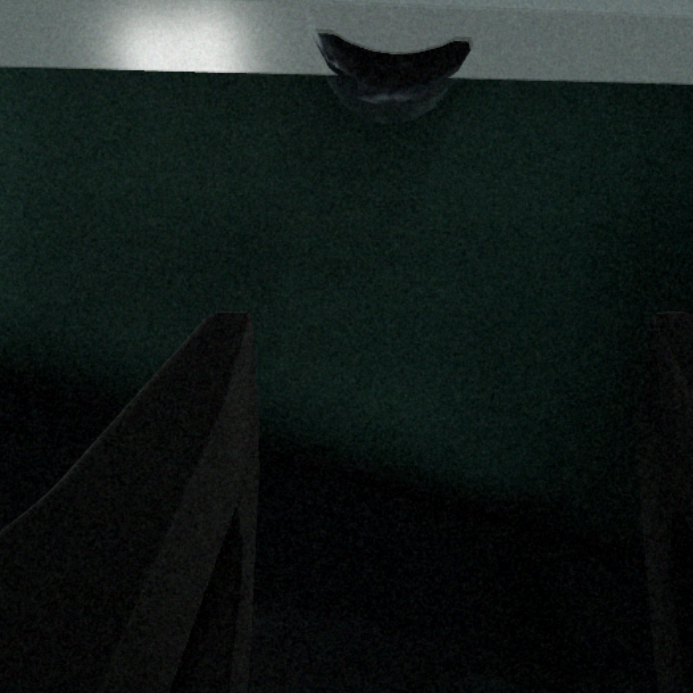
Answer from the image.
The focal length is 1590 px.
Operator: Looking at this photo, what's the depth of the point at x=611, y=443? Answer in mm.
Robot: The camera is 167mm from the point at x=611, y=443.
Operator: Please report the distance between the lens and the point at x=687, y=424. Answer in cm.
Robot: About 10.2cm from the camera.
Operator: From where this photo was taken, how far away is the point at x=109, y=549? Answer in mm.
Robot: 79mm, roughly.
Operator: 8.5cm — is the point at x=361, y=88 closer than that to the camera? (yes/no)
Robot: No.
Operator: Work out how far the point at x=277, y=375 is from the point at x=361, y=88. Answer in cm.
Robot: It's about 4.6cm.
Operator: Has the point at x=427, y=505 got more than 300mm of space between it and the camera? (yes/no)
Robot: No.
